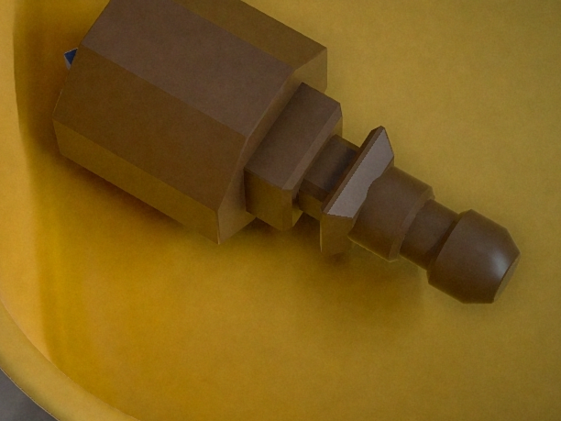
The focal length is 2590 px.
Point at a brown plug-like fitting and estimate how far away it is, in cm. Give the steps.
Position in the image: (191, 78)
Edges: (83, 38), (509, 281)
Size in pixels = sqrt((509 - 83)**2 + (281 - 38)**2) = 490 px
Actual size ~ 7.8 cm
Distance from the camera = focal length * actual size / size in pixels = 2590 * 7.8 / 490 = 41.2 cm
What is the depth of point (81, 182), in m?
0.442
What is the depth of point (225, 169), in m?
0.409
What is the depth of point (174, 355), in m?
0.431
